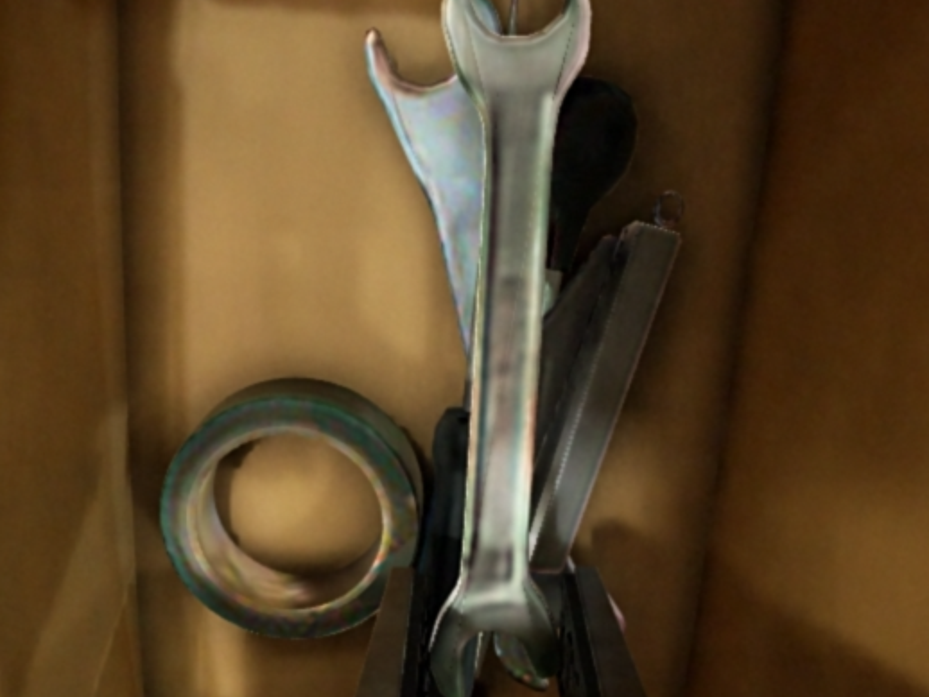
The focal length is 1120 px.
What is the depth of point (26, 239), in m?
0.181
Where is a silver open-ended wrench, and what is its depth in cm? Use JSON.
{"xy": [517, 176], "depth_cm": 17.0}
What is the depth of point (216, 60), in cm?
21.1
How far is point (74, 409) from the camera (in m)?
0.205
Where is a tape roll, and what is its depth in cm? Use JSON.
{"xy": [384, 457], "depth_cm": 21.6}
